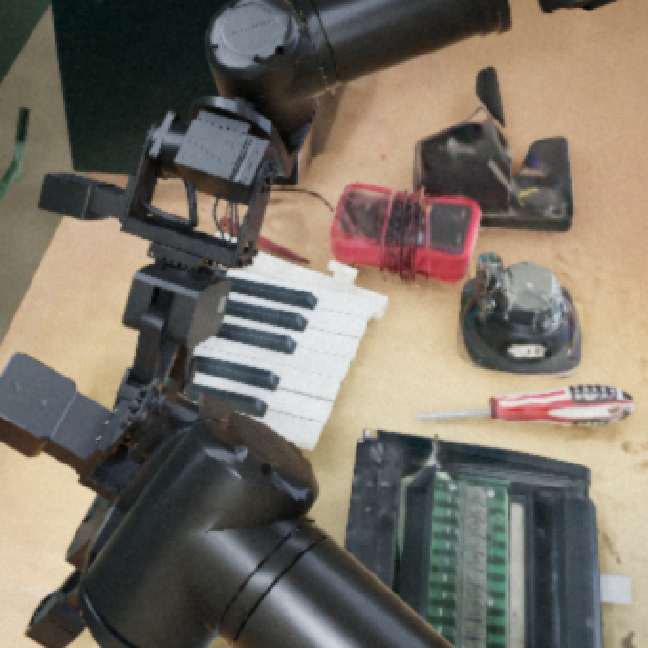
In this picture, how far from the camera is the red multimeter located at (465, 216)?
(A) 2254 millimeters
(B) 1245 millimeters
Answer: B
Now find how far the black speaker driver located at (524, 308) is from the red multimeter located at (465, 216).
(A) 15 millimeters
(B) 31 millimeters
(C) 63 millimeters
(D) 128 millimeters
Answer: D
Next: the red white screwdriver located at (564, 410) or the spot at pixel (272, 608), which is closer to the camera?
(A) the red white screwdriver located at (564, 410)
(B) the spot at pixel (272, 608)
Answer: B
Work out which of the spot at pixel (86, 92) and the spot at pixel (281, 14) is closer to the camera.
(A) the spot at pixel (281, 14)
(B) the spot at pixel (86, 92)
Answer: A
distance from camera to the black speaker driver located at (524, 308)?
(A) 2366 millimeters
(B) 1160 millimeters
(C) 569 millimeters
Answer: B
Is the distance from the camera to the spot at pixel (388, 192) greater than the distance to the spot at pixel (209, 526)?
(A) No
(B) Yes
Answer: B
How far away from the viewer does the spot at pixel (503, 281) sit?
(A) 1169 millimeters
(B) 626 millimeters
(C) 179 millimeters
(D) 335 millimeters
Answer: A
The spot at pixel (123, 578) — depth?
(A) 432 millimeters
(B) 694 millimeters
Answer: B
